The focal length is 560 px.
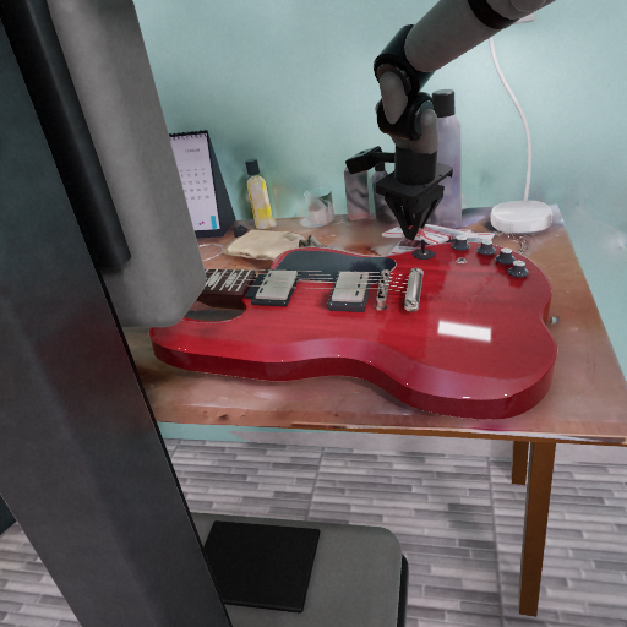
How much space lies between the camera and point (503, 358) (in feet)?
1.840

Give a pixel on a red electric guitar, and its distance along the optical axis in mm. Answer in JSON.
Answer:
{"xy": [492, 309], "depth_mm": 640}

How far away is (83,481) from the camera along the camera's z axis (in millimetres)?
447

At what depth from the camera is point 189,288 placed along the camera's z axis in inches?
21.20

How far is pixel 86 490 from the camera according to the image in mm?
452

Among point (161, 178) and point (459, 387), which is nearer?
point (161, 178)

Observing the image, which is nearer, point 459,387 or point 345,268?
point 459,387

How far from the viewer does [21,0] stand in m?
0.374

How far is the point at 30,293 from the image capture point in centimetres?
38.2

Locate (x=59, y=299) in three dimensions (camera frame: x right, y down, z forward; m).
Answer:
(-0.185, -0.010, 0.411)

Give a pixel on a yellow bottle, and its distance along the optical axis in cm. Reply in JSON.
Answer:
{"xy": [257, 208], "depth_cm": 103.0}

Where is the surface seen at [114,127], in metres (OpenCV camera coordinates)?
(-0.153, -0.143, 0.434)

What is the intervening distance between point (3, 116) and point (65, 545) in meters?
0.363

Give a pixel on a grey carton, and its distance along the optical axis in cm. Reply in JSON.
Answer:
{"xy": [360, 202], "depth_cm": 100.7}

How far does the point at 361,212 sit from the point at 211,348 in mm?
499

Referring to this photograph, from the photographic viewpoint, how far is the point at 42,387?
398 millimetres

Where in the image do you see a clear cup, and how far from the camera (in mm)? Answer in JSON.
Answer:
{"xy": [325, 201], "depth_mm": 1009}

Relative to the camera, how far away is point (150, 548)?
528 mm

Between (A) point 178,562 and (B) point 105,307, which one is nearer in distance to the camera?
(B) point 105,307

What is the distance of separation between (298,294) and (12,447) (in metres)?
0.358

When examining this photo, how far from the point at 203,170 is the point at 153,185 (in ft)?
1.836
